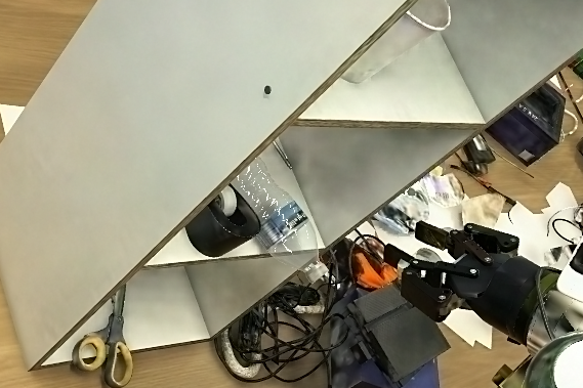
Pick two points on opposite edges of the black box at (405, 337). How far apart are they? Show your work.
Actual size: about 14.5 cm
Edges: (376, 289), (422, 365)
Size in the image = sqrt((422 - 376)^2 + (365 - 289)^2) = 89 px
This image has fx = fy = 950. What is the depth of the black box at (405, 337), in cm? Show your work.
Depth = focal length * actual size / size in the image = 950 * 14.5 / 89 = 154.8 cm
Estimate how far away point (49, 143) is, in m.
1.195
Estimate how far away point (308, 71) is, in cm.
83.5
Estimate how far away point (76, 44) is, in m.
1.131
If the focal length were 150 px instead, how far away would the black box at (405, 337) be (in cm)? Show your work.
Depth = focal length * actual size / size in the image = 150 * 14.5 / 89 = 24.4 cm
